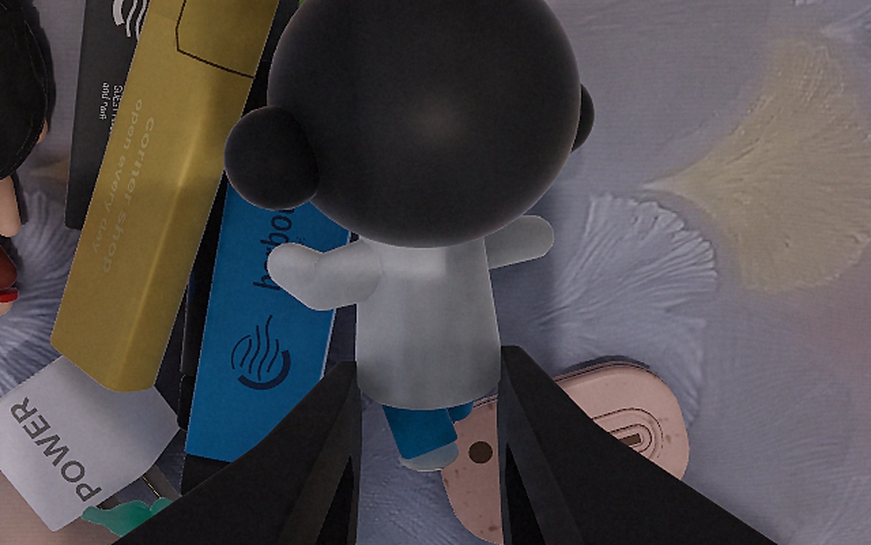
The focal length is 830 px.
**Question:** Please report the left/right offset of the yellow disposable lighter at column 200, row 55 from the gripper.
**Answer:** Approximately 0.039 m left.

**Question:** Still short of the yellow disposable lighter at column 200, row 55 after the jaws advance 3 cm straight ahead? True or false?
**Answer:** true

